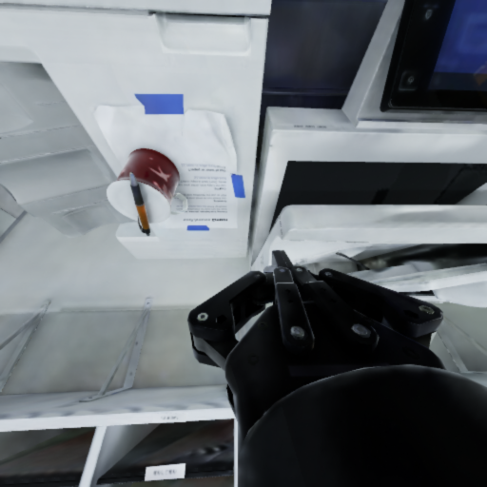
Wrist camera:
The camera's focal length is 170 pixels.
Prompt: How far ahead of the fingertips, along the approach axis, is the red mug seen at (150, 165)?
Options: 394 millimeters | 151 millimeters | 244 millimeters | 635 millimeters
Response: 151 millimeters

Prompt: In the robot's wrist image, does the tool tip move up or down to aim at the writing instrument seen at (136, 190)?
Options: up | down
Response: up

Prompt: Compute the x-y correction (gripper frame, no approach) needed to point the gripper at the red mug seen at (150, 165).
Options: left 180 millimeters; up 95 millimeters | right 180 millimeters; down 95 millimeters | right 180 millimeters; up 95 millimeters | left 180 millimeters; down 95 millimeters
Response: left 180 millimeters; up 95 millimeters

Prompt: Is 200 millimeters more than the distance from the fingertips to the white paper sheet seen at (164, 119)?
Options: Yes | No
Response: No

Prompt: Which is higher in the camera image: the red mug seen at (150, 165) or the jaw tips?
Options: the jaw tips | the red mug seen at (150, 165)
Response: the red mug seen at (150, 165)

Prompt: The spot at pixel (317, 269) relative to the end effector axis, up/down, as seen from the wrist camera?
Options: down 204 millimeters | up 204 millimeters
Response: down 204 millimeters

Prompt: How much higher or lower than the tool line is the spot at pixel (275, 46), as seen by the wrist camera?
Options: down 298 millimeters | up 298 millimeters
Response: up 298 millimeters

